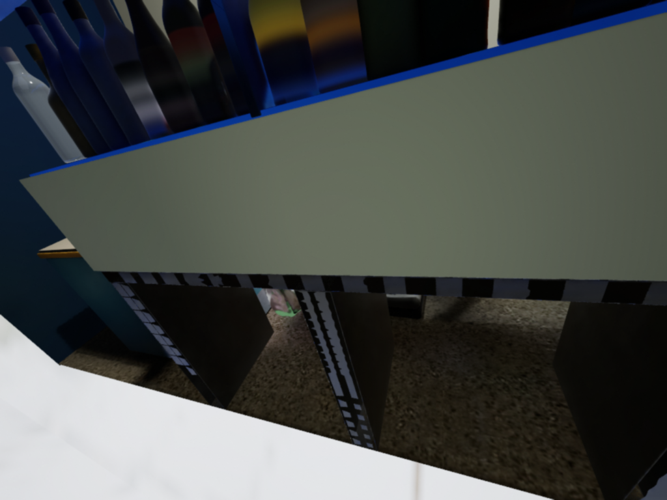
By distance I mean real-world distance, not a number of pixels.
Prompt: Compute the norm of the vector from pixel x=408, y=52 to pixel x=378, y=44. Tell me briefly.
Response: Close to 4.6 cm.

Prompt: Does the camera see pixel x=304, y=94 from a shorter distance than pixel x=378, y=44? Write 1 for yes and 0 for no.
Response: 0

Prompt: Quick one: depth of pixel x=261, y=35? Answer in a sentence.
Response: The depth is 43.9 cm.

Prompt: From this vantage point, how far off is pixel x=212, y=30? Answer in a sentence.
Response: The camera is 47.7 cm from pixel x=212, y=30.

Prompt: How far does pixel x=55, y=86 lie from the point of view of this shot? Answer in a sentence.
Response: The depth is 65.4 cm.

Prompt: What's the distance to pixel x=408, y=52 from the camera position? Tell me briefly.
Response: Close to 39.4 cm.

